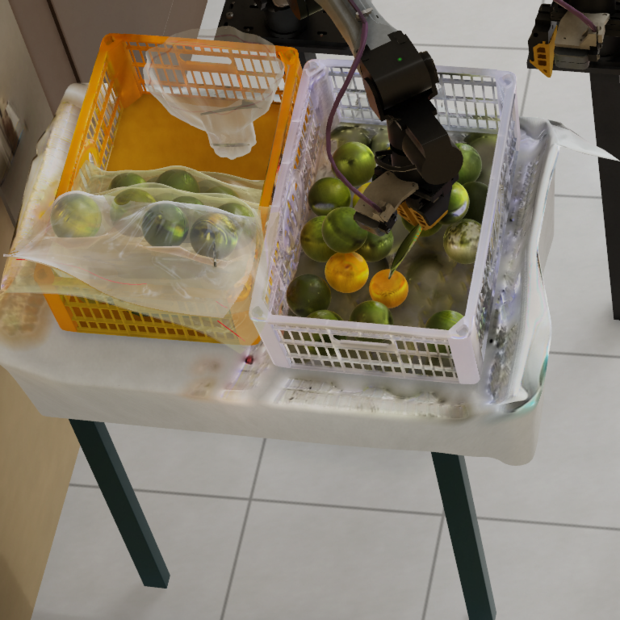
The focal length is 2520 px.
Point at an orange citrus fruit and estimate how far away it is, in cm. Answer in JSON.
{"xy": [345, 268], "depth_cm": 333.3}
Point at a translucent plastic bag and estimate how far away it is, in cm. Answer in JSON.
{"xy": [240, 80], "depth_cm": 350.0}
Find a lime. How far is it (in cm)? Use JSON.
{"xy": [307, 302], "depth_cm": 332.0}
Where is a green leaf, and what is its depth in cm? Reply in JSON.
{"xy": [413, 235], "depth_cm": 327.9}
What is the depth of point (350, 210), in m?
3.324
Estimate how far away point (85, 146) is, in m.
3.470
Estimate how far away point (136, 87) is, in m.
3.602
